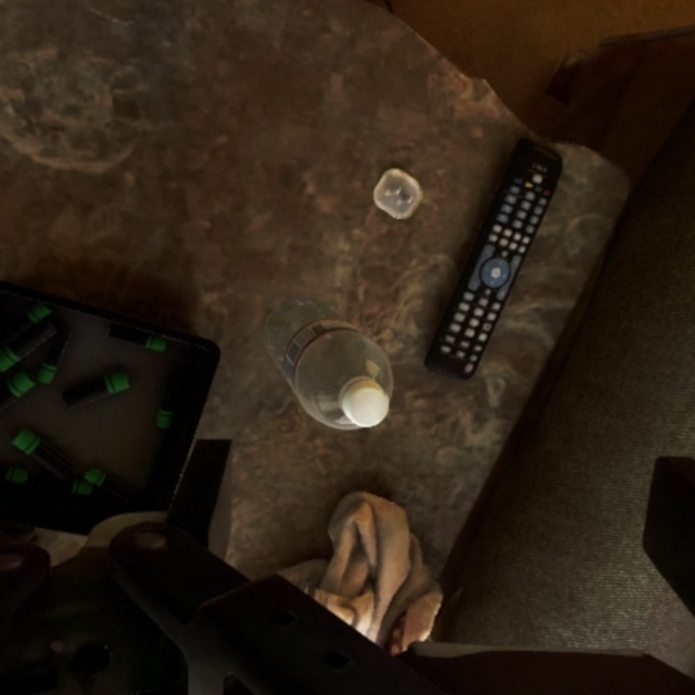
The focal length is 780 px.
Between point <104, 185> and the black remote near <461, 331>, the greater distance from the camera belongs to the black remote near <461, 331>.
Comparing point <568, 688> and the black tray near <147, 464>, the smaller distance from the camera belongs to point <568, 688>.
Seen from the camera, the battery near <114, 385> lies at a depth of 59.7 cm.
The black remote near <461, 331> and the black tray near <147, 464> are 28.3 cm apart.
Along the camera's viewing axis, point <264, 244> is 62.2 cm out.
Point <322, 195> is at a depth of 62.5 cm.
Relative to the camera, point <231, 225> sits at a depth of 61.1 cm.
